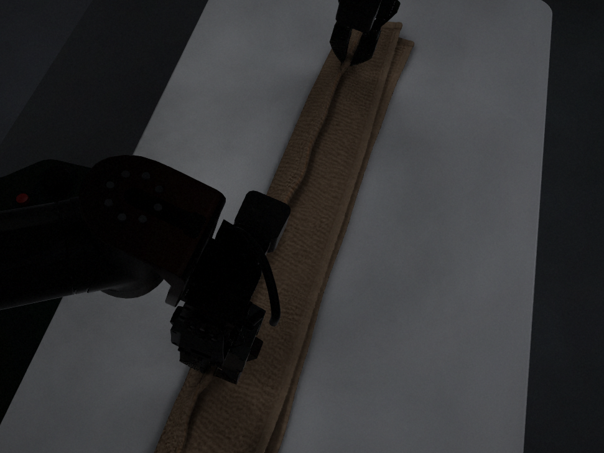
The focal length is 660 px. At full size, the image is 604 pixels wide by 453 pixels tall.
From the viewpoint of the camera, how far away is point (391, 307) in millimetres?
868

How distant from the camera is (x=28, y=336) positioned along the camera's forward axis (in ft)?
4.372

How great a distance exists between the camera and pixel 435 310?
867 millimetres

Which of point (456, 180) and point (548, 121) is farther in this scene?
point (548, 121)

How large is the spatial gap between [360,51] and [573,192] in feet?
3.909

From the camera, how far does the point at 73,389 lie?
0.803 meters

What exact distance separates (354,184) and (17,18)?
1.831 m

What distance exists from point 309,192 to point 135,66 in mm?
1438

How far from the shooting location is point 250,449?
75.5cm

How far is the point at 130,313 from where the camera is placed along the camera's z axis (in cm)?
85.8

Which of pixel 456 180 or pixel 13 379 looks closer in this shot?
pixel 456 180

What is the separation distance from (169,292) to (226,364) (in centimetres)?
17.0

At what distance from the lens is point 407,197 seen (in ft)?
3.154

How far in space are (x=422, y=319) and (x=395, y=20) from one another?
56.9 cm

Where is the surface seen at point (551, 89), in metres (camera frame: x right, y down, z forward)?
(0.821, -0.449, 2.184)

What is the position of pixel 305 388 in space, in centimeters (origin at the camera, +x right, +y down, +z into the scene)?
(0.5, 19.7, 80.9)

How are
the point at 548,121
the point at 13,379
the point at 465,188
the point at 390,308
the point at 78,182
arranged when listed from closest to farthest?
the point at 390,308
the point at 465,188
the point at 13,379
the point at 78,182
the point at 548,121

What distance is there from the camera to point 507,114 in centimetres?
105.0

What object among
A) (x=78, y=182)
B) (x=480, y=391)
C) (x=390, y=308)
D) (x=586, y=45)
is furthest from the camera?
(x=586, y=45)

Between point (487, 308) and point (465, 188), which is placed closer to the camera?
point (487, 308)

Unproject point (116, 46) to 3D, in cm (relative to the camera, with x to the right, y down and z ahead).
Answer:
(-62.7, -60.9, 223.4)

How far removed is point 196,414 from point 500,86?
2.301 feet

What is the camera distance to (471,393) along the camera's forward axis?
31.84 inches
